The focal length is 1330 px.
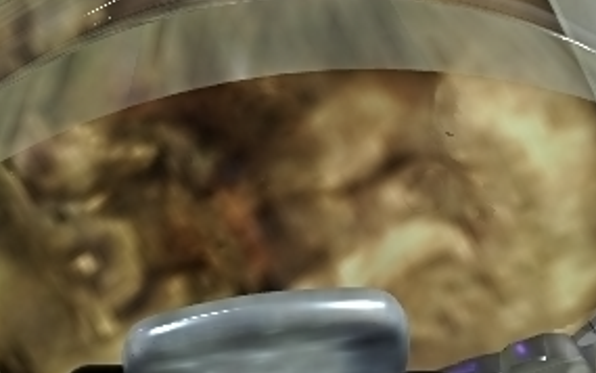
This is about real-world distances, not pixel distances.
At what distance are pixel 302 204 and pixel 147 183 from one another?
2.7 centimetres

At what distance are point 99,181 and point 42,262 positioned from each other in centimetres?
1.7

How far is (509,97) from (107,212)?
0.070m

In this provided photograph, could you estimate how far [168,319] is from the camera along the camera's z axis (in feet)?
0.344

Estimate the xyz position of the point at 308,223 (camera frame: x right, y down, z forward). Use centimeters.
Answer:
(0.2, 0.6, 22.9)

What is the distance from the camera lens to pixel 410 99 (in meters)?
0.227

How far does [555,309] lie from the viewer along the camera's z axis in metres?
0.235

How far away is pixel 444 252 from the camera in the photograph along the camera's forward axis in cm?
23.7

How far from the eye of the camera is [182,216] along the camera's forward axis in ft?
0.730

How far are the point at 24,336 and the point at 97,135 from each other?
0.037m

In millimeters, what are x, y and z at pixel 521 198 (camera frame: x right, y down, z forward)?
(38, 2, 227)

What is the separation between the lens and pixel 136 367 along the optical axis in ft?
0.356

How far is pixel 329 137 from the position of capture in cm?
22.2

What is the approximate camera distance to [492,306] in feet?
0.779

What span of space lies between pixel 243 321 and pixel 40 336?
12.8 centimetres

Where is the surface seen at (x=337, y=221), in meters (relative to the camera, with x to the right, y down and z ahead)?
(0.007, 0.006, 0.229)

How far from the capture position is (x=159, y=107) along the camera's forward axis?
8.72 inches
